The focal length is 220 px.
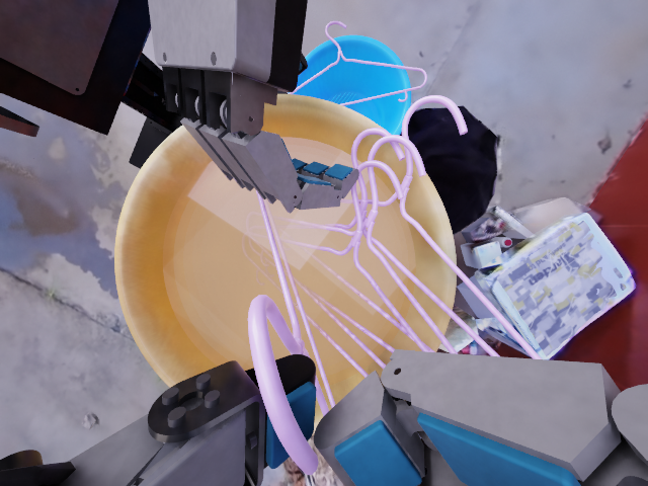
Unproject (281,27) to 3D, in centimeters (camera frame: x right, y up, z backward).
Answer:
(-2.0, 10.1, -10.2)

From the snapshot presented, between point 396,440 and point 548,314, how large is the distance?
3.617 ft

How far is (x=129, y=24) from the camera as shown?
1.127 ft

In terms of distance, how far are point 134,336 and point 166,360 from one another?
0.05 m

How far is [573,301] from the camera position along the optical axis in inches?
31.31

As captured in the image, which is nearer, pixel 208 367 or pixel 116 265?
pixel 116 265

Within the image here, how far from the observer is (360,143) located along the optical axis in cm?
24.4

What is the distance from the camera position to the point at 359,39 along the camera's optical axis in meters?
0.61

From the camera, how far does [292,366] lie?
0.273ft

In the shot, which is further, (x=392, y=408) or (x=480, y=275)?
(x=480, y=275)

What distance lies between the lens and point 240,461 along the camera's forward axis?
6.4cm

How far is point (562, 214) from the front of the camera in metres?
1.04

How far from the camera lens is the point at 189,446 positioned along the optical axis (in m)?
0.05

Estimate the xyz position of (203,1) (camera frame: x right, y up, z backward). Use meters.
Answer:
(-0.055, 0.109, -0.099)

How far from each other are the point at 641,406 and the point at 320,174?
0.729 feet

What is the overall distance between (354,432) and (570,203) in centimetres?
153.9

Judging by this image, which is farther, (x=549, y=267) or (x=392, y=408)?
(x=549, y=267)
